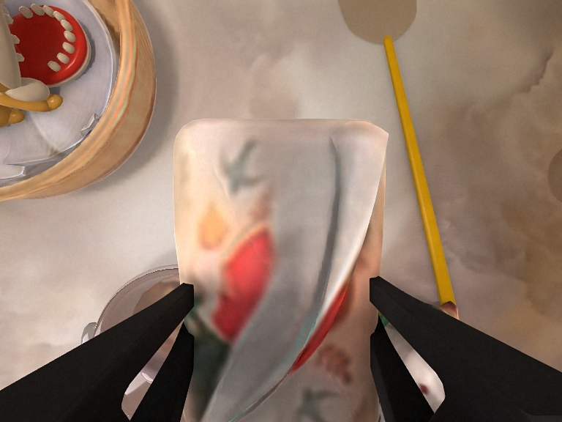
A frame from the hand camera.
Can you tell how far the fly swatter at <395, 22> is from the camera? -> 26.1 centimetres.
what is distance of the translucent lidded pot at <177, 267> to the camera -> Approximately 20.3 centimetres.
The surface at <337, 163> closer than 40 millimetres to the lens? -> nope
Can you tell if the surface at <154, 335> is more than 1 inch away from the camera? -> yep
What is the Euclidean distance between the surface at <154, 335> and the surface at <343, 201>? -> I get 7.3 centimetres.
